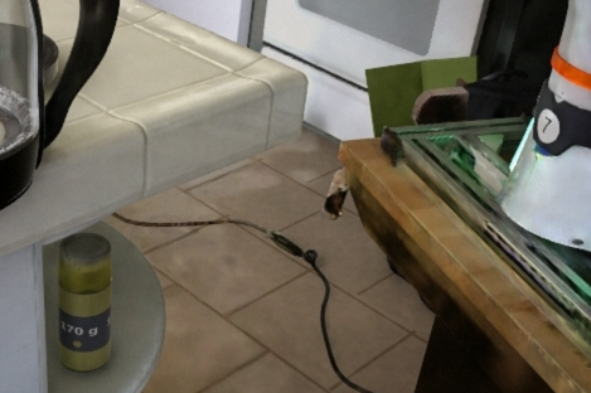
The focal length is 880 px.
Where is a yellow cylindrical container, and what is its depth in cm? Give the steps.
Position in the image: (77, 318)
Opposite edges: (59, 326), (110, 326)
Span in the image = 110 − 59 = 51 px
Real span ≈ 5.4 cm
Distance from the camera = focal length × real span / span in the image = 880 × 5.4 / 51 = 93.2 cm
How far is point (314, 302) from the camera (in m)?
2.071
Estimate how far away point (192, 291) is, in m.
2.078
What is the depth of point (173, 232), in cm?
228.8
